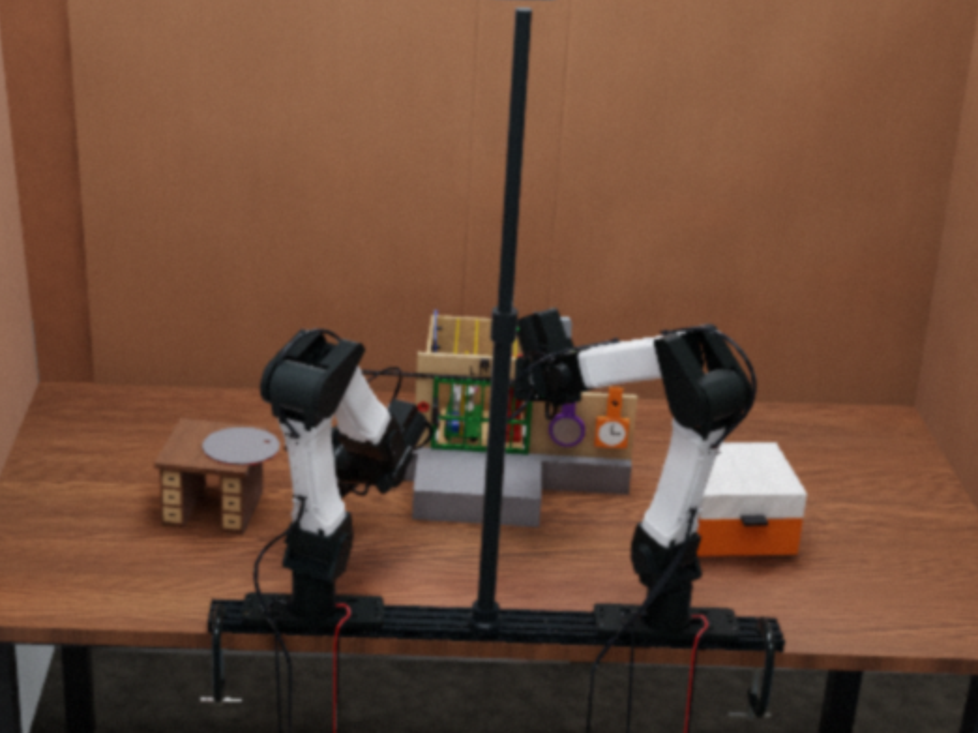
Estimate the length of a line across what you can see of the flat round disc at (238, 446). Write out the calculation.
Physical size: about 11.9 cm
Edge pixels: (202, 446), (278, 446)
Size in pixels = 278 - 202 = 76 px
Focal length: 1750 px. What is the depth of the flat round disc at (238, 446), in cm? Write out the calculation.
Depth = focal length * physical size / size in pixels = 1750 * 11.9 / 76 = 274.0 cm
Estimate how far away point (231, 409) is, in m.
3.115
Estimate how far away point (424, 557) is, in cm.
266.8
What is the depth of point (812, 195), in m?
2.990
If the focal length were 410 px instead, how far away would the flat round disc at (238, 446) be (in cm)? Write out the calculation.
Depth = focal length * physical size / size in pixels = 410 * 11.9 / 76 = 64.2 cm
